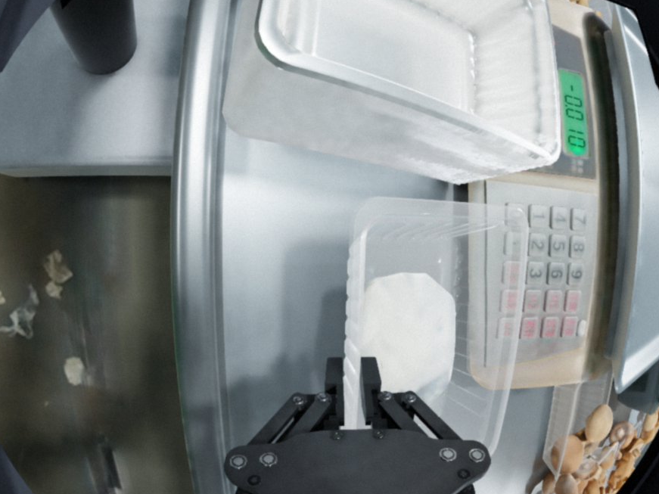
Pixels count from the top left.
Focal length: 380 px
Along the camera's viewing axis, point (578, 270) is 25 centimeters out.
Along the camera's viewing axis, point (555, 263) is 25 centimeters out.
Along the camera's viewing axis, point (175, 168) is 18 centimeters out.
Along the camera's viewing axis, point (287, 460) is 11 centimeters out.
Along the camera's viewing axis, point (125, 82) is 59 centimeters out.
